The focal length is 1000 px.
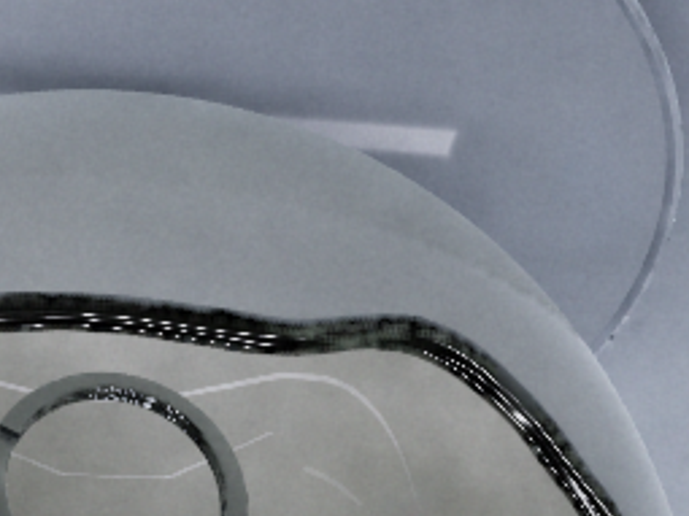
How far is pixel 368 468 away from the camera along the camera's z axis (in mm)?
180

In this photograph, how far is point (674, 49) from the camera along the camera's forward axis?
0.159 m

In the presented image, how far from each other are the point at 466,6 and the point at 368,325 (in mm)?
61

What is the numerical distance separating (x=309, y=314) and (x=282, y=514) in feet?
0.381

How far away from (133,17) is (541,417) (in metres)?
0.070

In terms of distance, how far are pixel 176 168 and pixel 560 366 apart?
0.040 metres

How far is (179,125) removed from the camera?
0.096 m

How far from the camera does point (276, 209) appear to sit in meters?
0.088

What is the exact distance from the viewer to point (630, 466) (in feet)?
0.327

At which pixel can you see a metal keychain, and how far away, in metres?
(147, 390), 0.116 metres

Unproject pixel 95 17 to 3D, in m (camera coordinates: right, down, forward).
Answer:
(-0.031, -0.030, 0.122)

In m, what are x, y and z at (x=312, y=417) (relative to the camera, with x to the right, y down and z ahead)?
(-0.006, 0.028, 0.181)

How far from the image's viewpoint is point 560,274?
0.568 feet

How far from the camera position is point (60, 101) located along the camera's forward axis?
100mm

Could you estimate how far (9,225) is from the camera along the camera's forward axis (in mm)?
79
